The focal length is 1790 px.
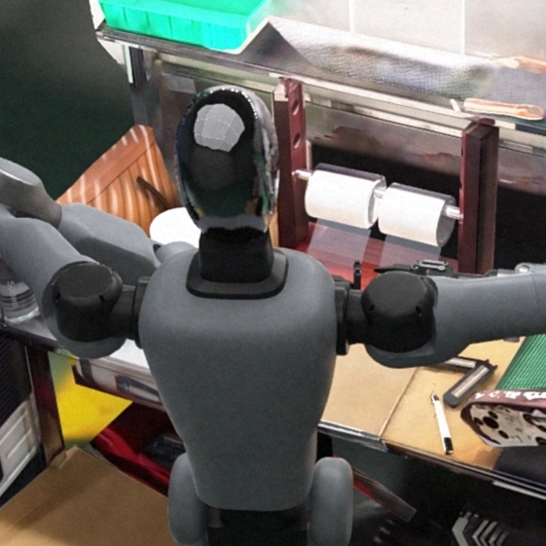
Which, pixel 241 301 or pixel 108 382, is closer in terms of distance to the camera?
pixel 241 301

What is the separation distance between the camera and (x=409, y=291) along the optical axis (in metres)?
2.44

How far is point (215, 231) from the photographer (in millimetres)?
2341

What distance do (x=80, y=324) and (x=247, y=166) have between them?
39.2cm

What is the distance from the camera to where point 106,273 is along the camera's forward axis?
2.52 metres

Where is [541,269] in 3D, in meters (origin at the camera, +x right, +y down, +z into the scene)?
(0.424, -0.006, 2.816)

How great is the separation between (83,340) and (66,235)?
1.149 feet

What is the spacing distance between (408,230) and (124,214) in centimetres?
54.4

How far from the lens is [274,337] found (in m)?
2.37

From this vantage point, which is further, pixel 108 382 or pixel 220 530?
pixel 108 382

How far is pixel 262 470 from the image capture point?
2.54 meters

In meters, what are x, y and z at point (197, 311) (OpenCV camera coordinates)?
(-0.102, 0.052, 2.394)

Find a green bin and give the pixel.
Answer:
[190, 18]

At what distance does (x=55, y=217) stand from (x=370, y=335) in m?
0.62

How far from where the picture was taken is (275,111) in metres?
3.23

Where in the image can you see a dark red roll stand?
[475, 181]

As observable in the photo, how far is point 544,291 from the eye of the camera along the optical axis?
2.45 m

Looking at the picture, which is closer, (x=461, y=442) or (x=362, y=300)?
(x=362, y=300)

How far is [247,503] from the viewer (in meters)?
2.60
